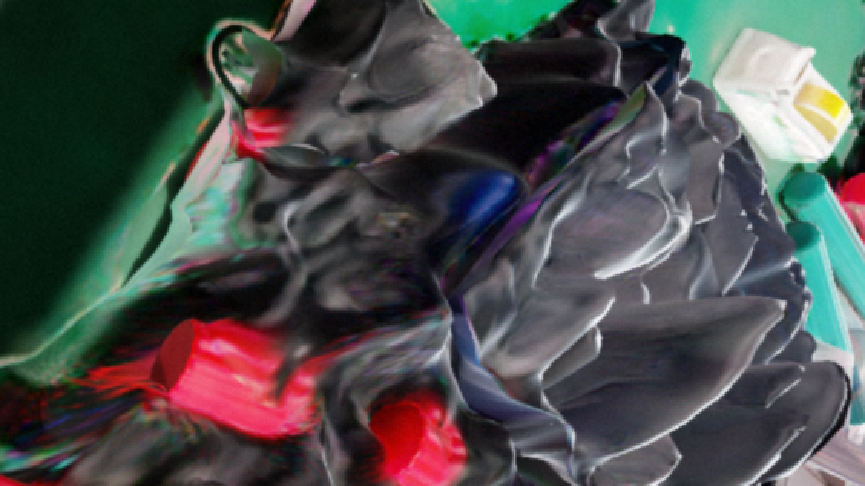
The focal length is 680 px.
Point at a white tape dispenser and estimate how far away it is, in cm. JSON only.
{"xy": [766, 97], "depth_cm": 50.6}
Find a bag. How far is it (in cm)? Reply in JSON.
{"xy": [612, 241], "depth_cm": 30.2}
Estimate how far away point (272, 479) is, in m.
0.278
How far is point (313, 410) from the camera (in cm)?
28.5
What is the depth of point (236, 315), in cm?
29.1
